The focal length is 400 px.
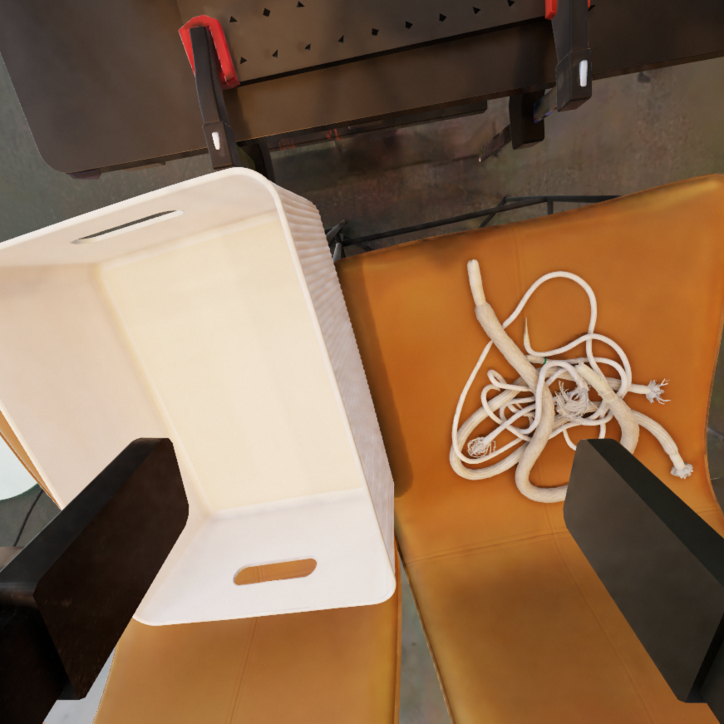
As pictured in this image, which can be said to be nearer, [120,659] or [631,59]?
[631,59]

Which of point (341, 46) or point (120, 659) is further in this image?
point (120, 659)

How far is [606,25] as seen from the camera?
0.314m

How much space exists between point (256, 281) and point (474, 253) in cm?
24.6

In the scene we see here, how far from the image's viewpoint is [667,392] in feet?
1.600

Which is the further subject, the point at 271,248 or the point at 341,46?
the point at 271,248

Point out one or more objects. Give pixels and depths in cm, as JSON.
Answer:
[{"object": "medium cream rope", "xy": [648, 423], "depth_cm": 49.5}, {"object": "medium white cord", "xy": [583, 400], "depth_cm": 47.8}, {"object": "thin white rope", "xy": [629, 379], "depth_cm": 47.6}, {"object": "thick cream rope", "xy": [499, 338], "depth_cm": 47.0}, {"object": "white plastic basket", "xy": [253, 425], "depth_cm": 50.7}]

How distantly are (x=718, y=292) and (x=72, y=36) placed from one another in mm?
653

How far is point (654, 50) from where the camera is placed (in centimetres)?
31.7

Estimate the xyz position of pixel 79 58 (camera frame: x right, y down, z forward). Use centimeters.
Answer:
(-21.6, -23.2, 32.4)

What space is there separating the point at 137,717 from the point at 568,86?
2.435ft

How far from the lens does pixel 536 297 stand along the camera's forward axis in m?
0.475

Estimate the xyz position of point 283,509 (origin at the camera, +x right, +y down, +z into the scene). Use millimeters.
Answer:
(-103, 200, 529)

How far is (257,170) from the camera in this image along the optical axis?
15.21 inches

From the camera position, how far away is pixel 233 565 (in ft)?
1.517

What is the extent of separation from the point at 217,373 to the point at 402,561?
1.138 feet

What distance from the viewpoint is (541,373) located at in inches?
18.38

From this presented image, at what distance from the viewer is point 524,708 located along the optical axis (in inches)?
14.71
